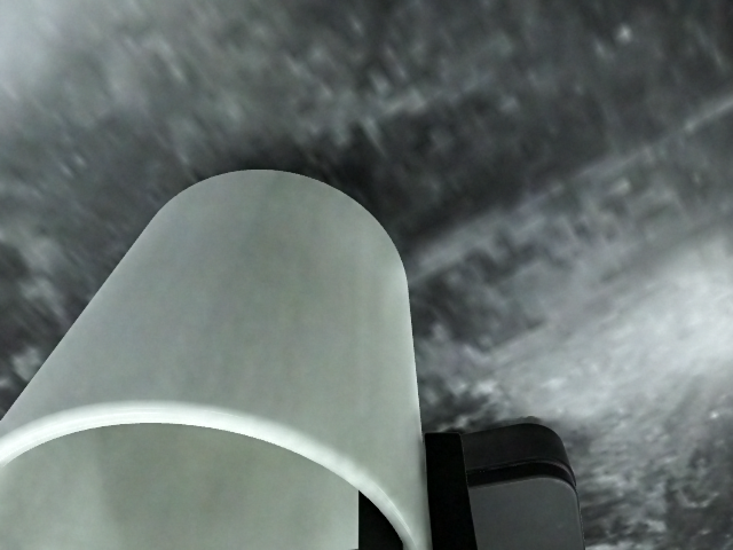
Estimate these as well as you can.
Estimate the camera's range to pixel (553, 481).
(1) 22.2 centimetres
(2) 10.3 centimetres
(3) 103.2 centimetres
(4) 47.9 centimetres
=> (1) 22.2 centimetres
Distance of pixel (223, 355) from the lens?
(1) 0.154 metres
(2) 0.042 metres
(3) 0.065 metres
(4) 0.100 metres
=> (4) 0.100 metres
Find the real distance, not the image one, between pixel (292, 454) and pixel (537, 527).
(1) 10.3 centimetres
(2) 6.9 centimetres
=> (1) 10.3 centimetres
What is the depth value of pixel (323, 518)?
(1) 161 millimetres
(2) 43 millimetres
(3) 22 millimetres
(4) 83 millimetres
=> (1) 161 millimetres
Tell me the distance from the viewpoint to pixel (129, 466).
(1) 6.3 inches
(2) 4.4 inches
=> (1) 6.3 inches
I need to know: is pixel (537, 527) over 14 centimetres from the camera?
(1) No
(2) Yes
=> (2) Yes
